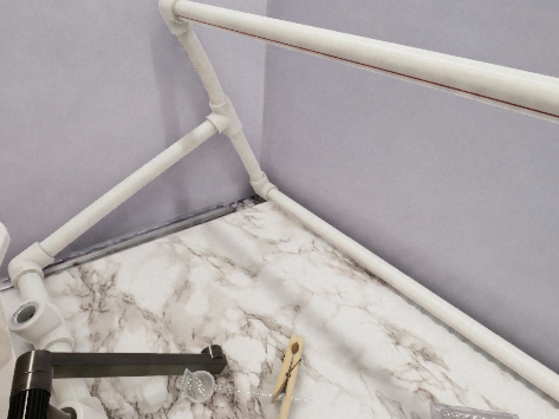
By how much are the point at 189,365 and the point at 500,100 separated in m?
0.378

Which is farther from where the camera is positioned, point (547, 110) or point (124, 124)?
point (124, 124)

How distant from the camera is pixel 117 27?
1.805 feet

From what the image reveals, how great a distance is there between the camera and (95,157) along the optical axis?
2.021 feet

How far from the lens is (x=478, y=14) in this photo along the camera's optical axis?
0.405 metres

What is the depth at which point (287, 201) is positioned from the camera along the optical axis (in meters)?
0.740

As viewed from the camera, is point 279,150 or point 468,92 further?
point 279,150

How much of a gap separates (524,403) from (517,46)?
398mm

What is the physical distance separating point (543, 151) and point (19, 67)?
628 millimetres

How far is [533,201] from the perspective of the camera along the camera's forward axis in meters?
0.419

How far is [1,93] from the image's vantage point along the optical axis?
0.508 m

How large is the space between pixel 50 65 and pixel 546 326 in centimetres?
70.0

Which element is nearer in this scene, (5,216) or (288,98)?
(5,216)

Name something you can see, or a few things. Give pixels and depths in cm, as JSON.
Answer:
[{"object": "clear utensil", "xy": [197, 387], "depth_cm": 41.7}, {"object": "dark grey faucet", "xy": [31, 406], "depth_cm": 32.1}, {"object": "wooden clothespin", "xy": [288, 375], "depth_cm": 44.2}]

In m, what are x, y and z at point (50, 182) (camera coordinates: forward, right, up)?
(0.593, -0.328, 0.041)

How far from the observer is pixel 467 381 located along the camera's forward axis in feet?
1.517

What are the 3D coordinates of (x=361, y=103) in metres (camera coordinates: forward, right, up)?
(0.570, 0.123, 0.160)

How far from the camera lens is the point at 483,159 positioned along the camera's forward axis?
0.449 metres
